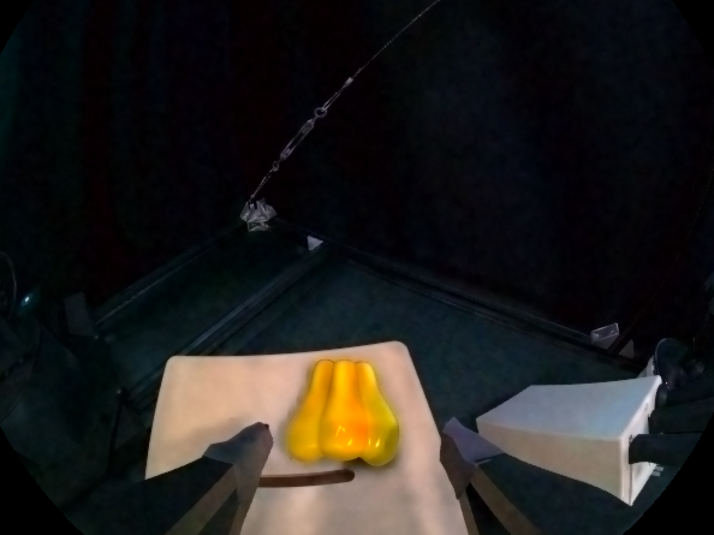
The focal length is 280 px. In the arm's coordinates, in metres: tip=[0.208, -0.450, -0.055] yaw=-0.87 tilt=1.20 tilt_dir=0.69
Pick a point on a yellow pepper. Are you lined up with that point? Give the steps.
Yellow pepper: at (345, 416)
Spot straight below the gripper: (352, 437)
Offset right in the picture ≈ -0.003 m
Offset up in the picture ≈ 0.009 m
Picture right, in the arm's axes = (cos(yaw), sin(yaw)) = (cos(-0.87), sin(-0.87)) = (0.645, -0.764)
Picture up, in the arm's axes = (-sin(yaw), cos(yaw)) = (0.764, 0.645)
Move = offset right * picture right + offset up * picture up = -0.003 * (0.645, -0.764) + 0.009 * (0.764, 0.645) = (0.005, 0.008) m
Target = tip + move = (0.208, -0.450) + (0.005, 0.008) = (0.213, -0.442) m
Length of the move = sqrt(0.005^2 + 0.008^2) = 0.009 m
Lined up (within 0.02 m)? 0.009 < 0.02, so yes
